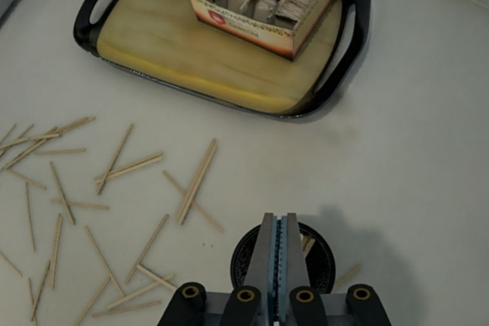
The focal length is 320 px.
am I lined up on the cardboard tea box @ (289,47) to within 4 cm
(Y/N)
N
tcp to the cardboard tea box @ (289,47) along the approach axis, how far
Report lengths in cm. Round it.
About 27 cm
From the end effector's own viewpoint, up or down to point at the tray @ (135,44)?
Up
